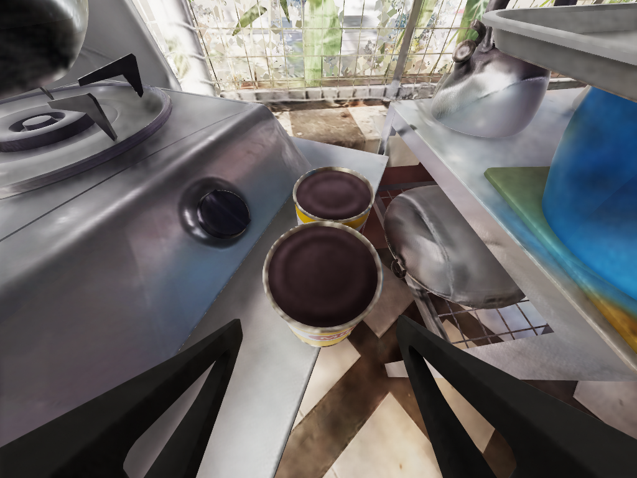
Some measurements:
1. I wonder which is closer to the gripper fingertips, the grey tray located at (576,43) or the steel pot located at (396,274).
The grey tray.
2. Specify the displacement of the fingertips to the surface at (632,107), resolved along the gripper's left-right, up-down and forward-back axes. I need it in cm.
Right by 22.8 cm / up by 12.7 cm / forward by 7.8 cm.
3. What do the fingertips have to move, sideways, up/down and forward/back, to reach the surface at (243,159)? I need it in cm.
Left by 7.9 cm / up by 9.6 cm / forward by 12.3 cm.
4. How far ahead along the tool axis is the cutting board located at (616,307) from the TCP? I need it in cm.
Approx. 5.8 cm.
5. Say whether the surface at (341,276) is less than 8 cm from the pincer tips. (yes/no)
Yes.
6. Quick one: lateral offset from the jaws to the cutting board located at (616,307)? I need it in cm.
Right by 27.1 cm.
